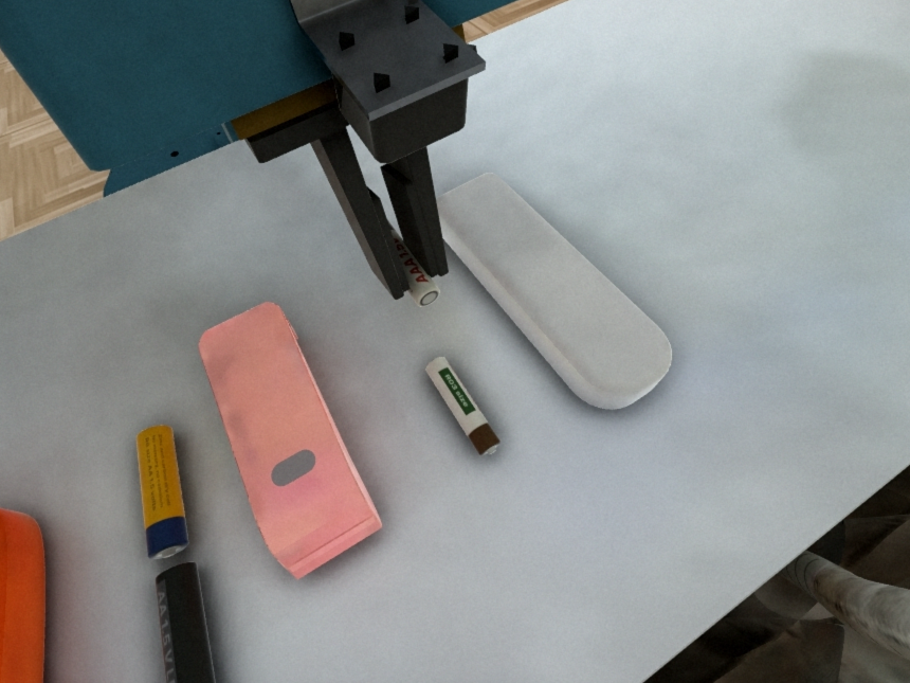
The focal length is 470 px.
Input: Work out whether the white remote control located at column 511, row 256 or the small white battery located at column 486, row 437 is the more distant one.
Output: the white remote control
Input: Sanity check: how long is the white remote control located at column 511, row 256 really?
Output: roughly 0.129 m
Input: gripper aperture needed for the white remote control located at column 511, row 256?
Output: roughly 0.043 m
